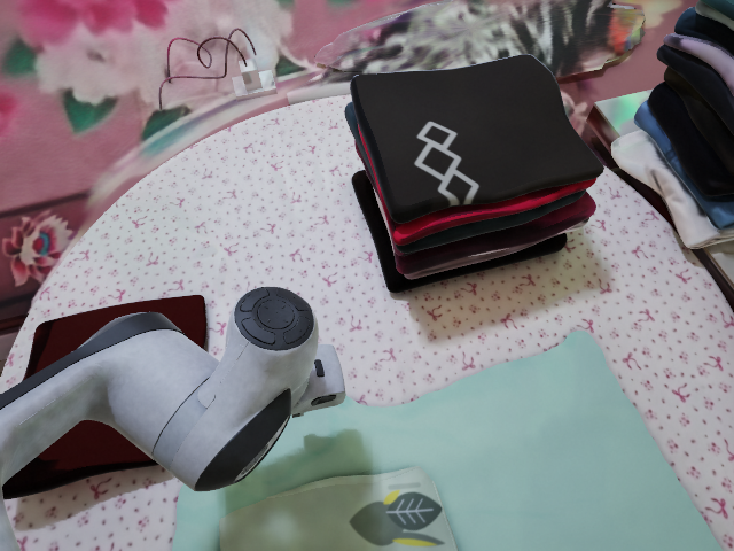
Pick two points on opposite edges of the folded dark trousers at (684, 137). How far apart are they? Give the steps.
Actual span ≈ 23.2 cm
Opposite edges: (652, 89), (723, 195)
Span in the image = √((723 − 652)² + (195 − 89)²) = 128 px
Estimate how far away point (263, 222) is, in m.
0.90
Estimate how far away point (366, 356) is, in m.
0.77
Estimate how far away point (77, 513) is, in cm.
66.0
